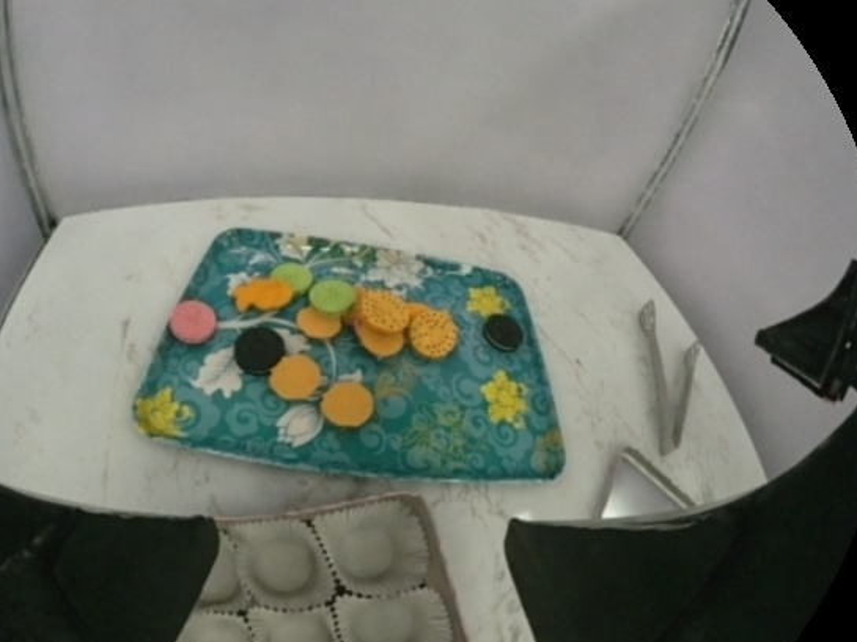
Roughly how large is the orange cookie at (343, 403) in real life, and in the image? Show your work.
Physical span ~ 4.2 cm
Edges: (320, 403), (372, 403)
Span in the image = 372 - 320 = 52 px
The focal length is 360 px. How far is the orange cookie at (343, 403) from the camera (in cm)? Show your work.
Distance from the camera = focal length * physical span / span in the image = 360 * 4.2 / 52 = 29.1 cm
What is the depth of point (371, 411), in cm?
28.2
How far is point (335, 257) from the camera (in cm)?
40.6
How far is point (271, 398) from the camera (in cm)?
28.3
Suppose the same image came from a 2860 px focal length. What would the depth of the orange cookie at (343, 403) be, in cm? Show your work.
Distance from the camera = focal length * physical span / span in the image = 2860 * 4.2 / 52 = 231.0 cm
